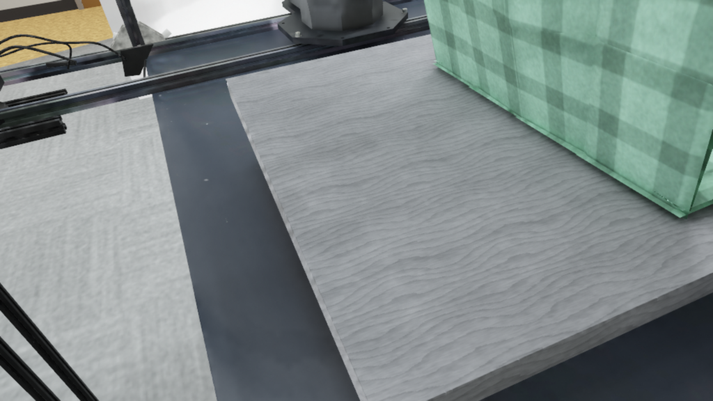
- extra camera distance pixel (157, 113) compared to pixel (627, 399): 34.4cm.
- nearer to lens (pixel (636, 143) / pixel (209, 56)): Pixel (636, 143).
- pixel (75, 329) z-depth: 125.6cm.
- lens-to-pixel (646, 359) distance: 26.9cm.
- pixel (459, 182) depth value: 28.2cm.
